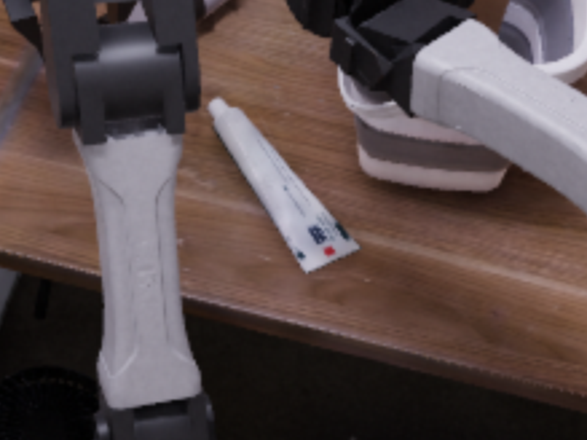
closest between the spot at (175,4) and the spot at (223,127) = the spot at (175,4)
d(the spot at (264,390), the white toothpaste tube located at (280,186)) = 97 centimetres
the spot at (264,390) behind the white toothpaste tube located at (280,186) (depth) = 92 centimetres
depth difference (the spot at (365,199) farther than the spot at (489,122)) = 38 centimetres
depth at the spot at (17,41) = 151 centimetres
